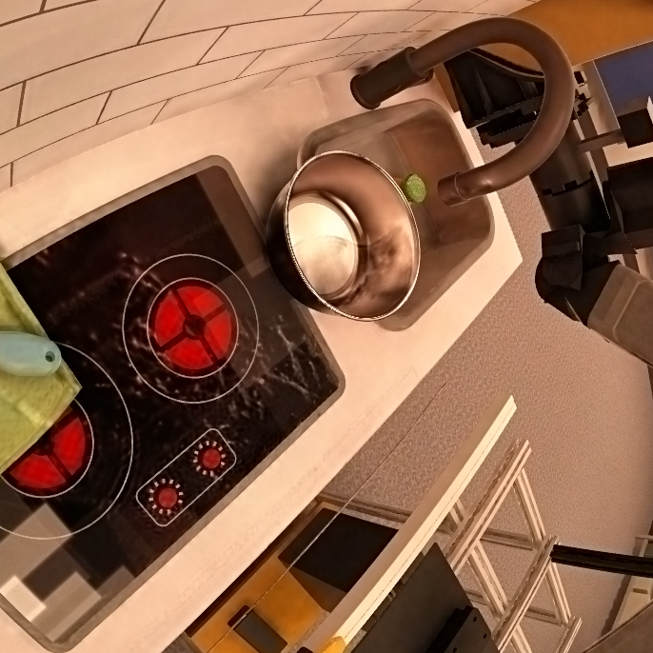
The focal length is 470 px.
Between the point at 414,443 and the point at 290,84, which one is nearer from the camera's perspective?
the point at 290,84

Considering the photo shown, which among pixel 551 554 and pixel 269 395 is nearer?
pixel 269 395

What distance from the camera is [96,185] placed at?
0.819ft

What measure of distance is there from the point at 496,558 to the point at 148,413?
174.1cm

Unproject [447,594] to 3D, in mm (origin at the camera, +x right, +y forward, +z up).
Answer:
(117, 402, -265)

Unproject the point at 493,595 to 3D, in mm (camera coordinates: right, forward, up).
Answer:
(205, 493, -334)

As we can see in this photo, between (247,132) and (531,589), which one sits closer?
(247,132)

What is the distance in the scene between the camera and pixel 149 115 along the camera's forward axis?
25.5 centimetres

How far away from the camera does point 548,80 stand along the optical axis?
255mm

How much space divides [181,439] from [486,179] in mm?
261

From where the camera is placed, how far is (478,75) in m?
0.34

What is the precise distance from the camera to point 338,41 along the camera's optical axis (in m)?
0.29

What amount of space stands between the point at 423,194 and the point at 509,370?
1.41 metres

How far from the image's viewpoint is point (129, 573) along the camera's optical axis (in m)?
0.23

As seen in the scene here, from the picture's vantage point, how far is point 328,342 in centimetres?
34.9

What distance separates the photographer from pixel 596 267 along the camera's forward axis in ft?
1.03

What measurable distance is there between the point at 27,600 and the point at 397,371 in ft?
1.05
